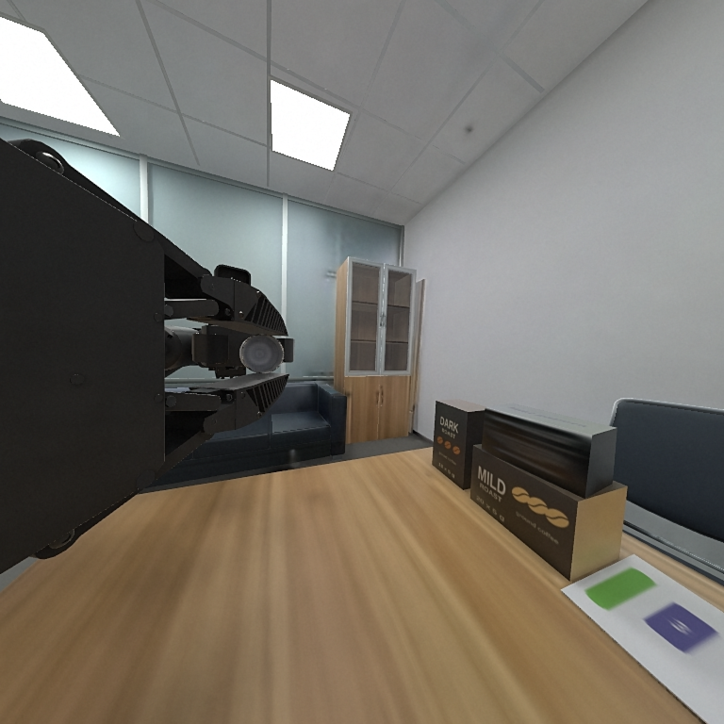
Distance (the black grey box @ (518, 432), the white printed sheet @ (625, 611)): 19 centimetres.
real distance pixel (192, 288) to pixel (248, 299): 3 centimetres.
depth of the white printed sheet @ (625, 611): 22 centimetres.
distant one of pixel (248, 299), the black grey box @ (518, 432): The black grey box @ (518, 432).
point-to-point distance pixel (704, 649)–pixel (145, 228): 49 centimetres.
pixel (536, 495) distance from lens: 29 centimetres.
